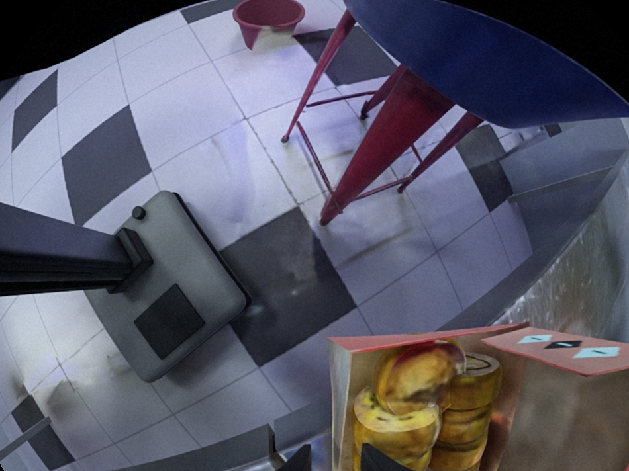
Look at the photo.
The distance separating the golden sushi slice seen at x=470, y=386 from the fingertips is 7.1 cm.
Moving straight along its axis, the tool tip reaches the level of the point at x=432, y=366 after 1.8 cm.
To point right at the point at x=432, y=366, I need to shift 4.6 cm to the right and 3.4 cm up.
